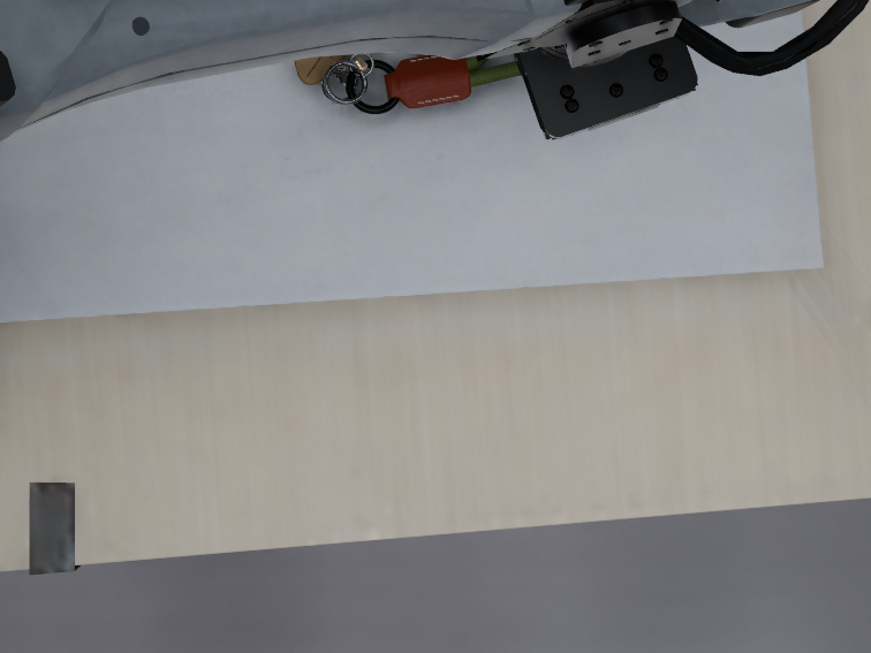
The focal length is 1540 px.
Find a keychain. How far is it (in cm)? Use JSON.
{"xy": [415, 81], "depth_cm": 74.2}
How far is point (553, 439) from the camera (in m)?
0.766
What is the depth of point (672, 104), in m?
0.759
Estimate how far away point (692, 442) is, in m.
0.770
